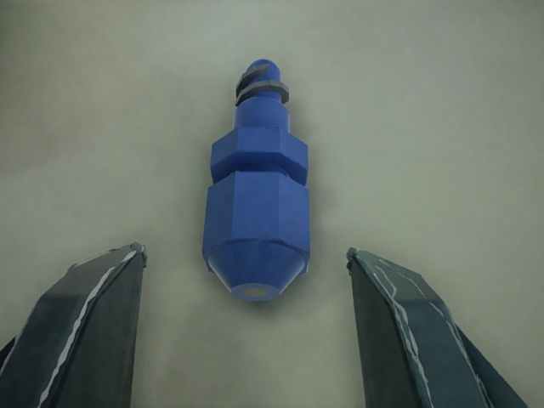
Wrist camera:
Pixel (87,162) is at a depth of 5.4 inches.
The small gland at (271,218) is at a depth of 4.0 inches.
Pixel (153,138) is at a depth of 5.6 inches.
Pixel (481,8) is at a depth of 6.6 inches.
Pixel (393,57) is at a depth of 6.2 inches.
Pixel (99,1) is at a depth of 6.7 inches.
